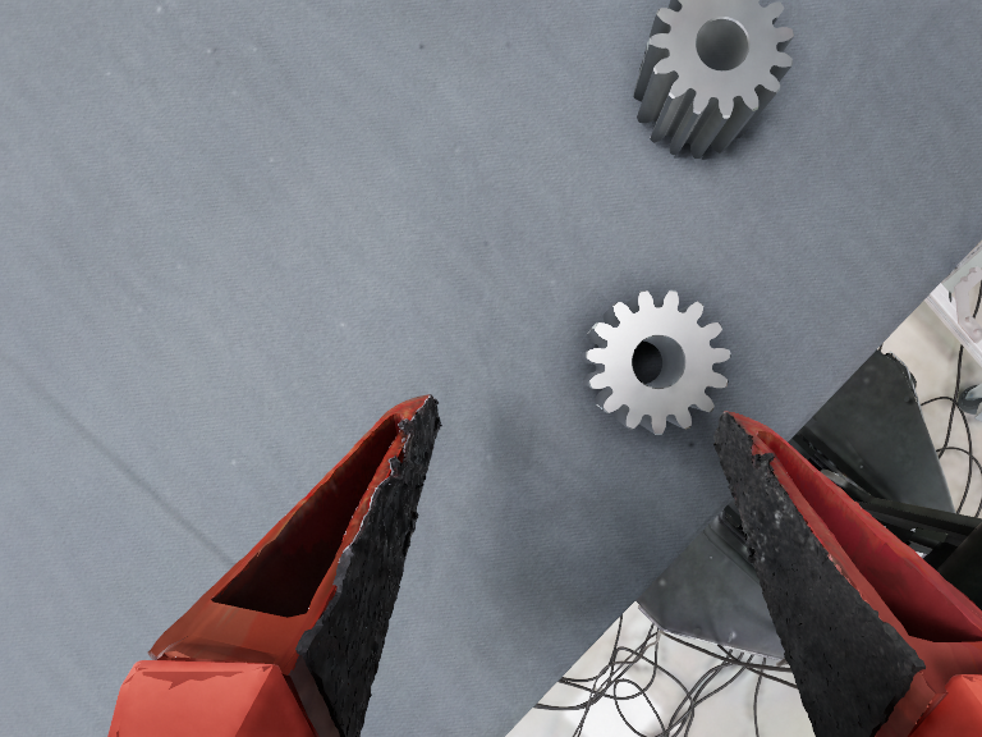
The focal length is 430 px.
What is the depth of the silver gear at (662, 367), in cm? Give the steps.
Real span ≈ 4.3 cm
Edges: (606, 311), (707, 411)
Span in pixels = √((707 - 606)² + (411 - 311)²) = 142 px
Distance = focal length · real span / span in pixels = 430 · 4.3 / 142 = 13.0 cm
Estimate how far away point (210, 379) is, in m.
0.149
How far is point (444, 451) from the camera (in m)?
0.149
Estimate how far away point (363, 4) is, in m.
0.149
